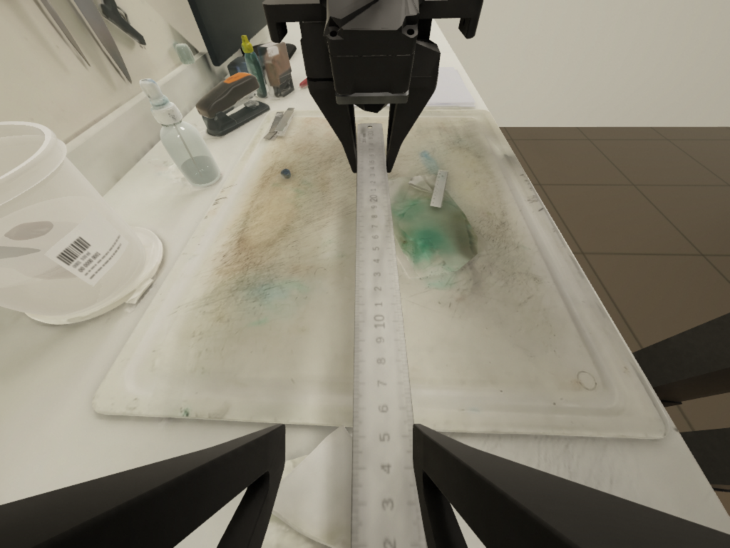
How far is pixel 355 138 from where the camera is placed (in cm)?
20.0

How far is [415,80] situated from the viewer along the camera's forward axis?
136 mm

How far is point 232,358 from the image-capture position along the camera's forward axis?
0.660 ft

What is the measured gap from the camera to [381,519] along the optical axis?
8.7 centimetres

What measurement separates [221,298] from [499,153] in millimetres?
414

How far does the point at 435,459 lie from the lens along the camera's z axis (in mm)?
62

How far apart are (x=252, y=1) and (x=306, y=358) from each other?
95.0 cm

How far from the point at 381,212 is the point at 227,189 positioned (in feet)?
0.835

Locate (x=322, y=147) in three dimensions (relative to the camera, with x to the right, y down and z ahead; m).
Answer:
(-0.065, -0.195, 0.393)

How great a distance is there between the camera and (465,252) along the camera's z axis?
261 millimetres

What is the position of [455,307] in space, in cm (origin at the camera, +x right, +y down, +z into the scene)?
(8.0, 2.9, 22.5)

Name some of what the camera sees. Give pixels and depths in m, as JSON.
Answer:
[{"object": "clear spray bottle", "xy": [184, 150], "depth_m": 0.308}, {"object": "green stained sheet", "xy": [426, 234], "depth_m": 0.277}]

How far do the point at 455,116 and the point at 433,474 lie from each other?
52.7 centimetres

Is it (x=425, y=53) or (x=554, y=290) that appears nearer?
(x=425, y=53)

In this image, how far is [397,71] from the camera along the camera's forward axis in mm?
78

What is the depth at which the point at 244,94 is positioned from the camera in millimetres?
442

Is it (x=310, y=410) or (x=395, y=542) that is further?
(x=310, y=410)

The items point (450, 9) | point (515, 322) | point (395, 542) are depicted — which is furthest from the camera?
point (515, 322)
